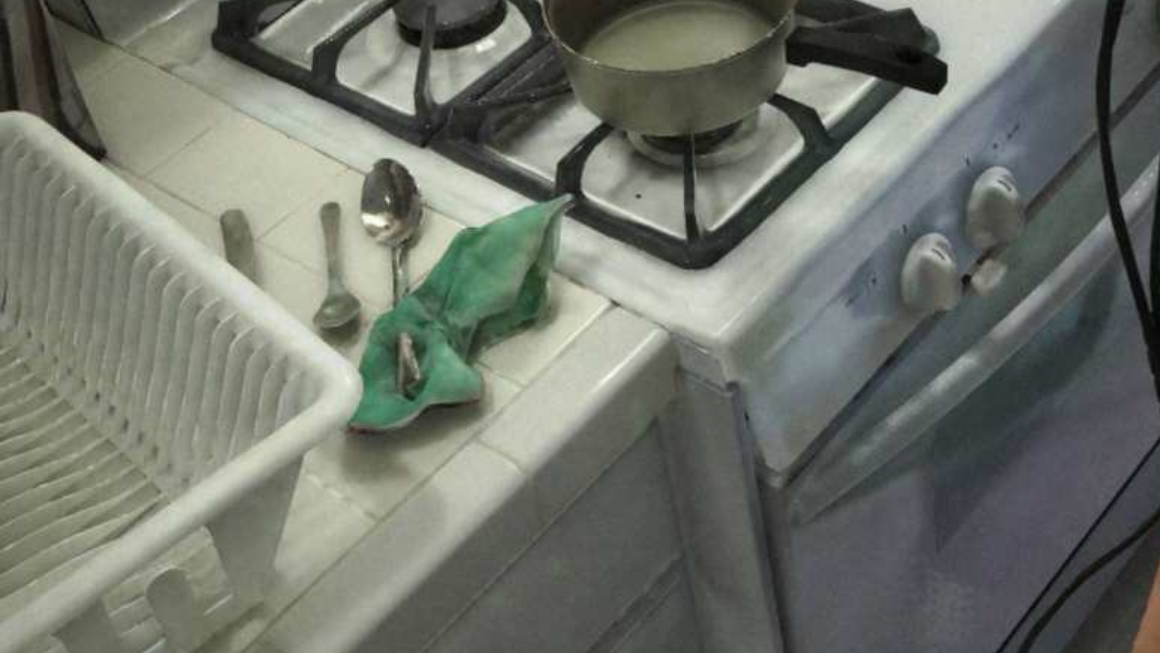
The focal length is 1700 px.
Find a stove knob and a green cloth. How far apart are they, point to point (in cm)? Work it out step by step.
Stove knob: at (999, 195), depth ≈ 110.6 cm
Green cloth: at (448, 327), depth ≈ 97.3 cm
Offset in the image plane ≈ 34.5 cm
Depth offset = 110.6 − 97.3 = 13.3 cm
Distance = √(offset in the image plane² + depth offset²) = √(34.5² + 13.3²) = 37.0 cm
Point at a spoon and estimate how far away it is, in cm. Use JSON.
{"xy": [394, 220], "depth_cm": 105.2}
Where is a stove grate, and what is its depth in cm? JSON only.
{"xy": [530, 87], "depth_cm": 114.1}
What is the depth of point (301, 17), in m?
1.25
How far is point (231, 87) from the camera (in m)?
1.18
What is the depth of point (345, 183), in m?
1.08
